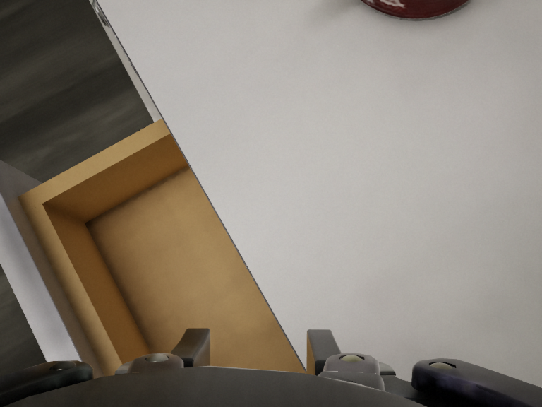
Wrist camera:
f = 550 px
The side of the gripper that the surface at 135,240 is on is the left.
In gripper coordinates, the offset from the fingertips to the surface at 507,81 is 135 millimetres to the right, 117 millimetres up and 136 millimetres forward.
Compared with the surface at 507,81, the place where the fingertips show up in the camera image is lower.
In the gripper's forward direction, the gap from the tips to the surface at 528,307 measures 113 millimetres.
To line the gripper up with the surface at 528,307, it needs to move 135 millimetres to the right.
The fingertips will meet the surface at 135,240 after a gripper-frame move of 107 millimetres to the left, 20 millimetres up and 282 millimetres forward.
